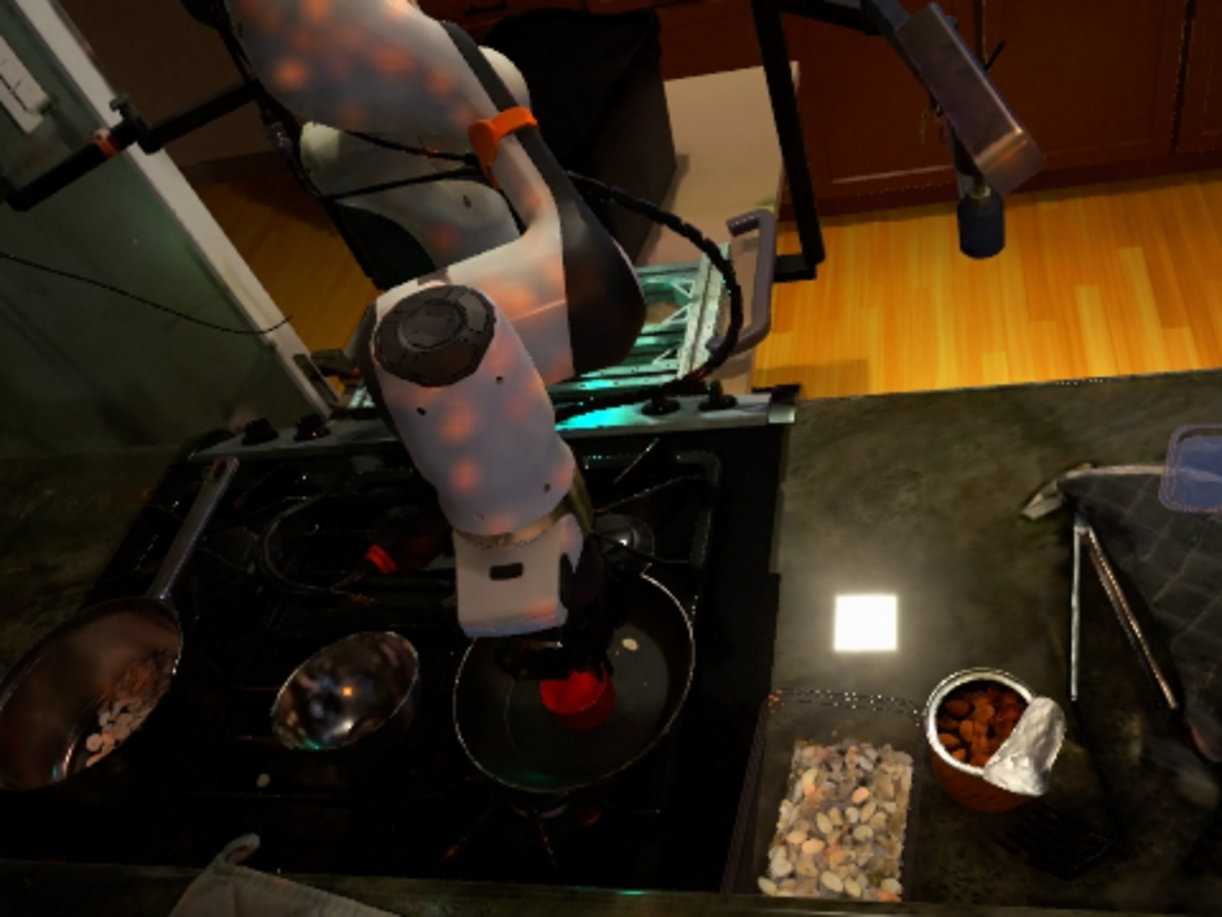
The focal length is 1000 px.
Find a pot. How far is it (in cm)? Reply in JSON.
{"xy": [80, 671], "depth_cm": 92.2}
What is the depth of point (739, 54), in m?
2.411
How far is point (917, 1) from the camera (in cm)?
226.3
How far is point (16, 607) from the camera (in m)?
1.155
